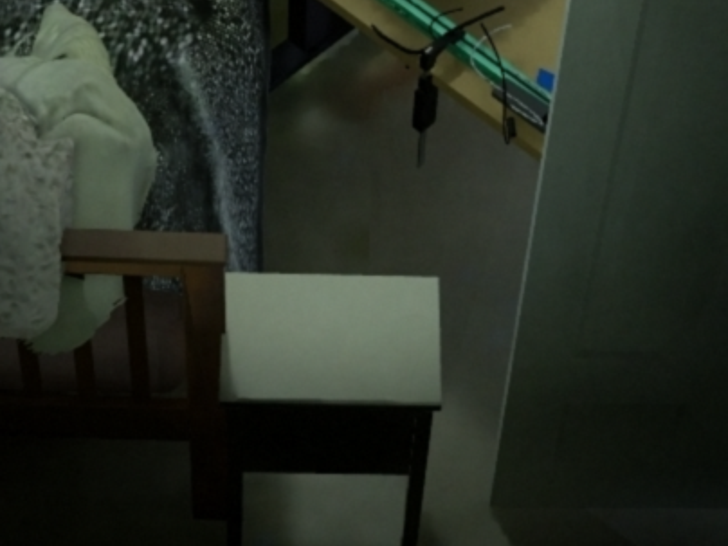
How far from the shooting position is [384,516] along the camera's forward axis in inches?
194.24

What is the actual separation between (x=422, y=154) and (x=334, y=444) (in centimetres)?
72.1

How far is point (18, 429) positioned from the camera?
4740 mm

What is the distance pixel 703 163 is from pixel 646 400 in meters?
0.731

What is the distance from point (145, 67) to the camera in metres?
4.758

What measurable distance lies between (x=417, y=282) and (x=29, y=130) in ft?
2.479

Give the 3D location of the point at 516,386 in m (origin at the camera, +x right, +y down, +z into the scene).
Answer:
(0.289, 0.216, 4.705)

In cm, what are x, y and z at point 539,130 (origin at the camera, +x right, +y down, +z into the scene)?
(32.7, -26.5, 459.9)

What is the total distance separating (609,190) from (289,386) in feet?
2.206

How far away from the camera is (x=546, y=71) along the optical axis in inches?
186.42

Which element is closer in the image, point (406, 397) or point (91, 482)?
point (406, 397)

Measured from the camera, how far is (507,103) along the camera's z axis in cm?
462.4

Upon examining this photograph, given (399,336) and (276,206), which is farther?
(276,206)

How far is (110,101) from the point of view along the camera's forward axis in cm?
444.1

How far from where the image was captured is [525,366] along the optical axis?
4651mm

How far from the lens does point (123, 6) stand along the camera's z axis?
15.812ft

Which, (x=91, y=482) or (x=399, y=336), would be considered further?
(x=91, y=482)
